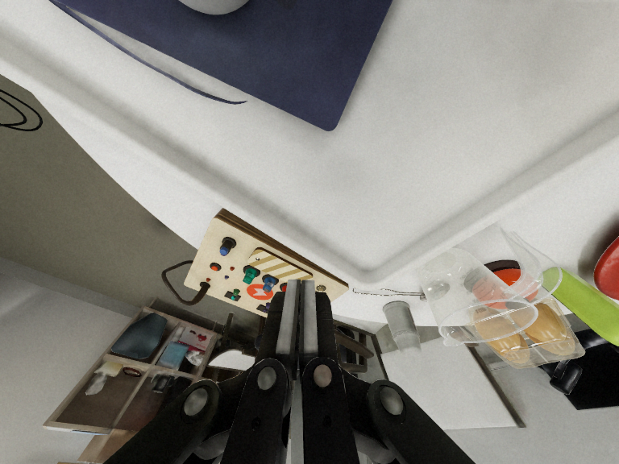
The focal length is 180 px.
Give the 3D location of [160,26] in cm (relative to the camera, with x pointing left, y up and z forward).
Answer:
(9.3, 12.9, 11.4)

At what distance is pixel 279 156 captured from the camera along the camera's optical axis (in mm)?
174

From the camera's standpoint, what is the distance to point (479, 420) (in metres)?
0.70

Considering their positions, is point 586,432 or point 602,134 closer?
point 602,134

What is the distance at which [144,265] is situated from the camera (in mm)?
1434

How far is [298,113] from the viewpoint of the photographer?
0.450 ft

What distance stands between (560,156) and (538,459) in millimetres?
1071

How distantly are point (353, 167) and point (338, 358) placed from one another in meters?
0.92

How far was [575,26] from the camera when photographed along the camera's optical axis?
0.12 metres

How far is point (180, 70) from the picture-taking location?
5.54 inches

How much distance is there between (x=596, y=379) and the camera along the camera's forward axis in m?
0.59

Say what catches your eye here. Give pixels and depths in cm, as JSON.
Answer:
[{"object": "clear plastic cup", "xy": [464, 294], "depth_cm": 17.5}, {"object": "notebook", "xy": [315, 74], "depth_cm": 12.3}, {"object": "grey shaker", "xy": [409, 347], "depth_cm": 25.8}]

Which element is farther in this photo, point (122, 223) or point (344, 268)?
point (122, 223)

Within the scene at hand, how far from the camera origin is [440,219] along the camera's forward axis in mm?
206

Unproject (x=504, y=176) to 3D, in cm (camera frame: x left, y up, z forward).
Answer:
(-18.8, 5.4, 17.5)

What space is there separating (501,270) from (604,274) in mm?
109

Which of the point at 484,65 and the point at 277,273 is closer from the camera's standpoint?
the point at 484,65

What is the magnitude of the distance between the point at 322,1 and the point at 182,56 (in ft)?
0.31
